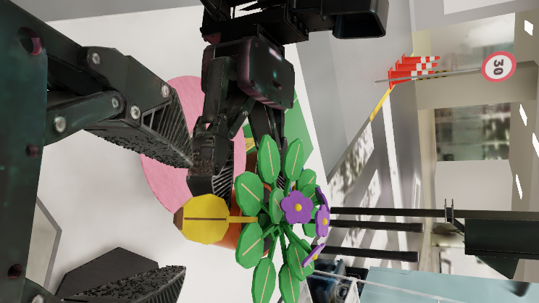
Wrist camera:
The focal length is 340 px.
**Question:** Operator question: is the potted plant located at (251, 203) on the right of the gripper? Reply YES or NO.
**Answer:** YES

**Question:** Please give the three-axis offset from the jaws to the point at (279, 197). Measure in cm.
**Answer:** The displacement from the fingertips to the point at (279, 197) in the end-effector frame is 4.3 centimetres to the right, 1.6 centimetres up and 6.8 centimetres forward.

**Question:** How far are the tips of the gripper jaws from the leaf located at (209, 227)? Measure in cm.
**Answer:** The distance separating the leaf located at (209, 227) from the fingertips is 4.0 centimetres.

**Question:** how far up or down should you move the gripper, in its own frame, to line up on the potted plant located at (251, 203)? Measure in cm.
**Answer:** The gripper-frame vertical offset from the gripper line to the potted plant located at (251, 203) comes out to 1.0 centimetres up.

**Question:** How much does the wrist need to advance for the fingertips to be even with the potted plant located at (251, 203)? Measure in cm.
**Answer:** The axial distance from the jaws to the potted plant located at (251, 203) is 5.5 centimetres.

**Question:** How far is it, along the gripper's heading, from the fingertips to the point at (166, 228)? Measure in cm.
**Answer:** To be level with the point at (166, 228), the gripper must still advance 27.4 centimetres.

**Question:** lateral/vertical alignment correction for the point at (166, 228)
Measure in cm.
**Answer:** Relative to where the gripper currently aims, the point at (166, 228) lies 15.8 centimetres to the left and 1.3 centimetres down.

